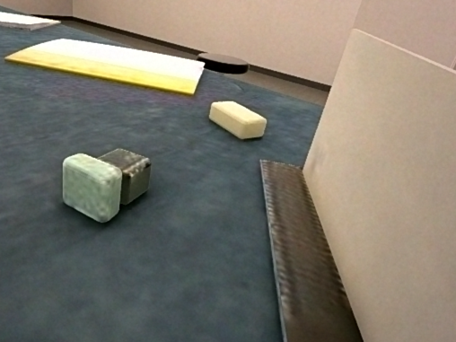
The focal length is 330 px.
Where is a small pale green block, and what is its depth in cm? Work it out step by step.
Location: (83, 193)
Opposite edges: (62, 176), (120, 199)
Apparent size = sqrt((120 - 62)**2 + (199 - 176)**2) = 62 px
True size ~ 2.7 cm
Distance = focal length * true size / apparent size = 330 * 2.7 / 62 = 14.4 cm
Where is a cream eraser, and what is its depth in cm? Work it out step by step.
Location: (231, 116)
Opposite edges: (210, 106), (262, 133)
Apparent size = sqrt((262 - 210)**2 + (133 - 106)**2) = 59 px
True size ~ 4.9 cm
Distance = focal length * true size / apparent size = 330 * 4.9 / 59 = 27.4 cm
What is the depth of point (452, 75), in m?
0.090
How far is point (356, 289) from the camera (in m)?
0.116
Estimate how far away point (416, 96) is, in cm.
10.4
